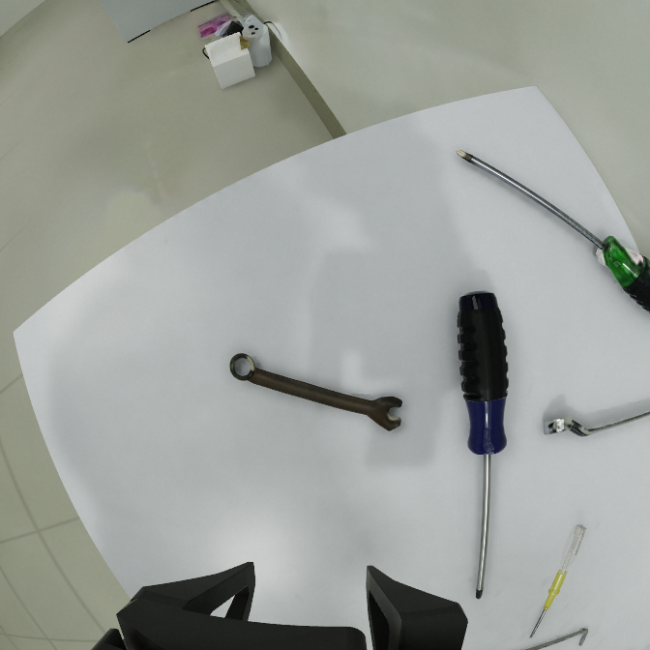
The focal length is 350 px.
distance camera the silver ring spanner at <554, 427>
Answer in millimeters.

I'd estimate 216mm.

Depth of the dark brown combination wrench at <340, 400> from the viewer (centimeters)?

Estimated at 23.6cm.

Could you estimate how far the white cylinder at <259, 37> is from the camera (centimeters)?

Looks like 94.7cm.

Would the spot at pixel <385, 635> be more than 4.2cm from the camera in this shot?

yes

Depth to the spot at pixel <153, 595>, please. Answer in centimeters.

I'd say 7.4cm.

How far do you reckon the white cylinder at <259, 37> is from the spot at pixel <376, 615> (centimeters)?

Best guess: 145.7cm.

